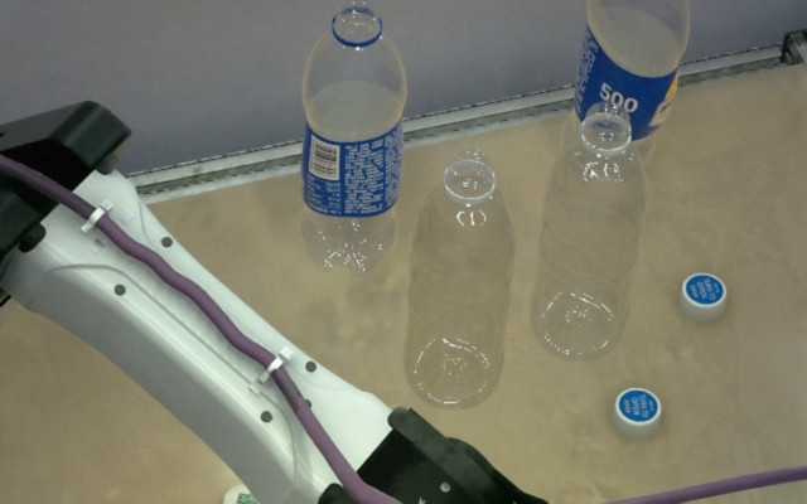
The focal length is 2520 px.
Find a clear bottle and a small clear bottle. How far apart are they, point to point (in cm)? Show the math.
Clear bottle: pixel (349, 204), depth ≈ 161.3 cm
Small clear bottle: pixel (569, 270), depth ≈ 156.2 cm
Difference in the image plane ≈ 14.3 cm
Depth difference = 161.3 − 156.2 = 5.1 cm
Straight-line distance = √(difference in the image plane² + depth difference²) = √(14.3² + 5.1²) = 15.2 cm
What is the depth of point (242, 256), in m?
1.683
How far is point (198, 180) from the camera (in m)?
1.756
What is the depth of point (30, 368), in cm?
161.7
